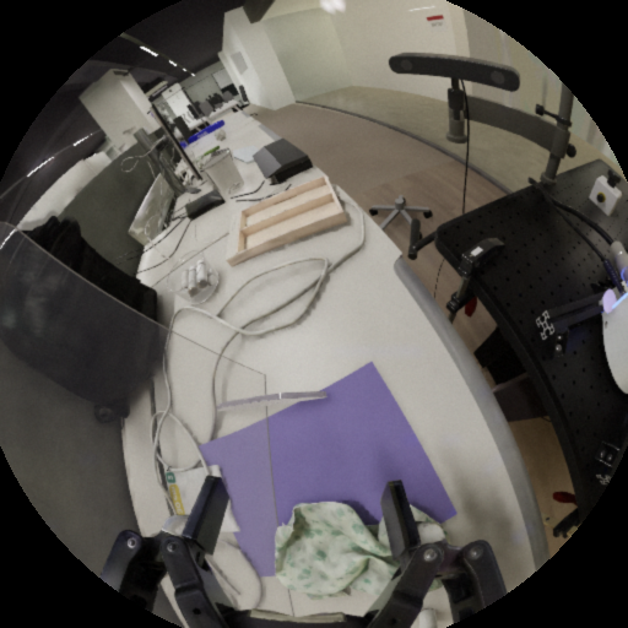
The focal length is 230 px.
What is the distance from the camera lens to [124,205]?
727 mm

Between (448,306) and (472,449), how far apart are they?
0.228m

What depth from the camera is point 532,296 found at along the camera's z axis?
22.9 centimetres

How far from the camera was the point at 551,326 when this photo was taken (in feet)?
0.599

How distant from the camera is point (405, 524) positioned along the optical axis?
0.062 metres

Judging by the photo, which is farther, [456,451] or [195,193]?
[195,193]

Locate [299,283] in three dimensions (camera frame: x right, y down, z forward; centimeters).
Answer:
(-2.6, -5.5, 42.9)

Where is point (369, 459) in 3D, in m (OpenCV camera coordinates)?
(0.073, 0.190, 0.260)

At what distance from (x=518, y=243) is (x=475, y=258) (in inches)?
5.21

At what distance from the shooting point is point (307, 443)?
29.4 cm

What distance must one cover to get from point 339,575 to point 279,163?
906 mm

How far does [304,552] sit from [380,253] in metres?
0.496

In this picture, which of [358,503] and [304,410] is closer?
[358,503]

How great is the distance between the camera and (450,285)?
1.076 m

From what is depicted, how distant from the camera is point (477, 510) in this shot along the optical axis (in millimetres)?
175

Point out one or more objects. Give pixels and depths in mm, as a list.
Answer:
- wooden tray (260,228): 537 mm
- dark grey box (283,160): 617 mm
- clear container (199,292): 462 mm
- translucent container (228,171): 640 mm

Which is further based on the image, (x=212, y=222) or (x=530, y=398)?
(x=212, y=222)

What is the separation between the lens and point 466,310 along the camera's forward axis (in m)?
0.410
